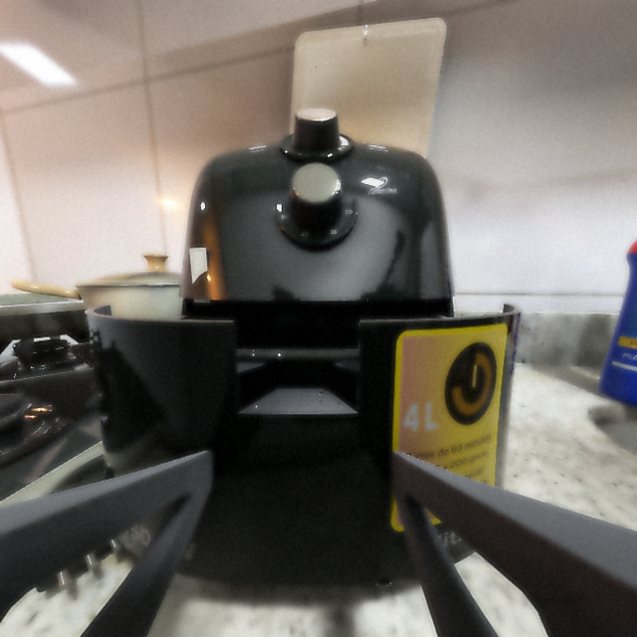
From the fingertips, how far forward (along the gripper axis) is the glass lid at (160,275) in cm? Tell me briefly.

Approximately 27.9 centimetres.

For alignment with the glass lid, would you move the gripper left or right? Tell me briefly.

Should be left.

State the up/down offset of the glass lid from the gripper's pointing line in the gripper's frame. Report lengths in cm. Tell me briefly.

Approximately 12.1 centimetres up.

